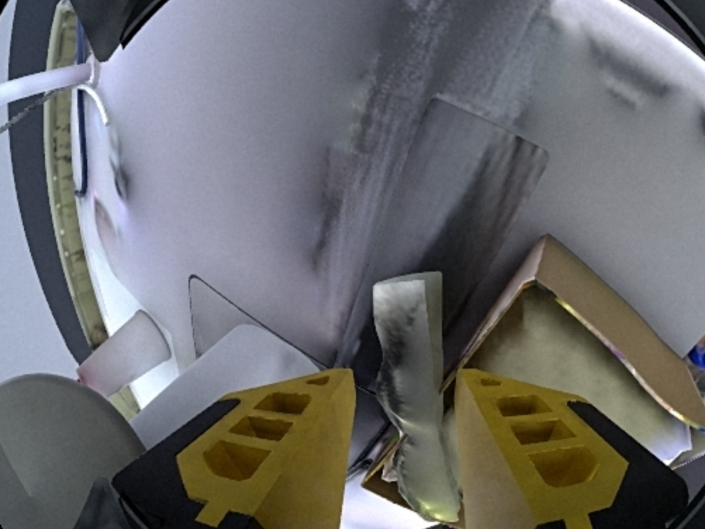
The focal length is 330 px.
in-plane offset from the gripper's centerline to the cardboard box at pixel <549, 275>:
44 millimeters right and 29 millimeters up
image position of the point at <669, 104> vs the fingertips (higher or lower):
higher
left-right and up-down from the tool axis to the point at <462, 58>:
20 millimeters right and 97 millimeters up
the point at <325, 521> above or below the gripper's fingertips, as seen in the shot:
below
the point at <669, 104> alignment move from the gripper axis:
95 millimeters right and 90 millimeters up
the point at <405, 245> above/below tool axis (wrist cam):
21 millimeters up
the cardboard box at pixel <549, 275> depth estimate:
95 millimeters
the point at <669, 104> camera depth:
81 millimeters
